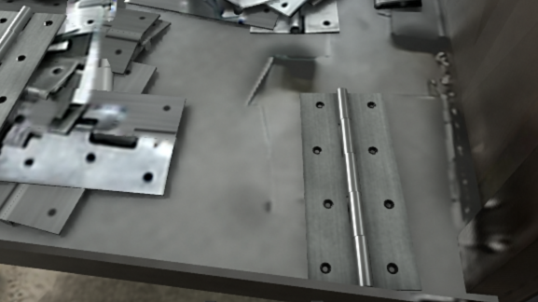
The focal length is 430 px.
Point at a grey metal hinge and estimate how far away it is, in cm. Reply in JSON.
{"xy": [360, 259], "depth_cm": 21.6}
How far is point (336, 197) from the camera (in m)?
0.242
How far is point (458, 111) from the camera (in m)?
0.282
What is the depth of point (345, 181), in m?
0.249
